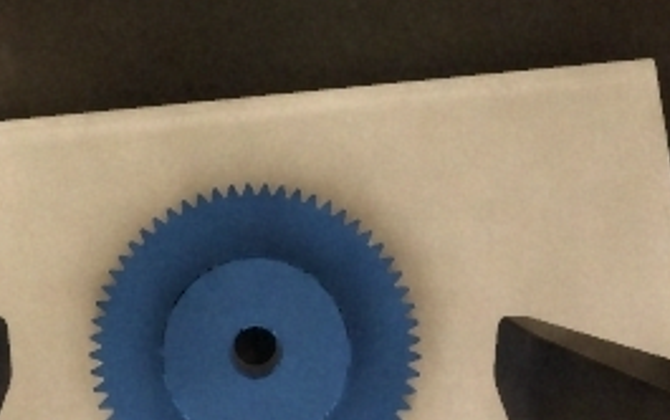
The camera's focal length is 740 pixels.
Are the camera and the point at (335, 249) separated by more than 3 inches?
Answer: yes
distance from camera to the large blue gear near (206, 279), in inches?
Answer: 5.0 inches, roughly.
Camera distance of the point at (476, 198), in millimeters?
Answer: It's roughly 156 millimeters from the lens.
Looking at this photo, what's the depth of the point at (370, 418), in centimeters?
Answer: Roughly 13.8 centimeters from the viewpoint.
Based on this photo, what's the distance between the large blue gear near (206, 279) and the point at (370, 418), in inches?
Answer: Around 1.6 inches, point to point.
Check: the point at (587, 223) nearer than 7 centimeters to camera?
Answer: no
